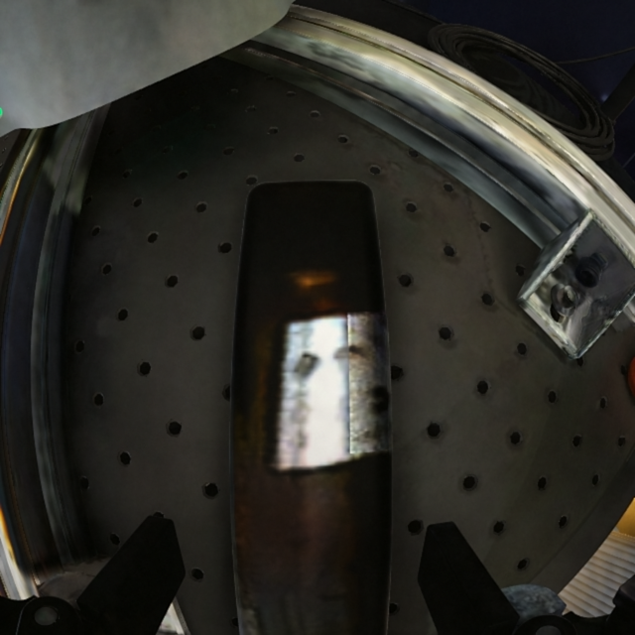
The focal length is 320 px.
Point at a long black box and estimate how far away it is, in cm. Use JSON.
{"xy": [287, 503], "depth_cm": 7.1}
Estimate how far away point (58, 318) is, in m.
0.106
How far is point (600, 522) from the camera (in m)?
0.097
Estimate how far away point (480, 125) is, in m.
0.104
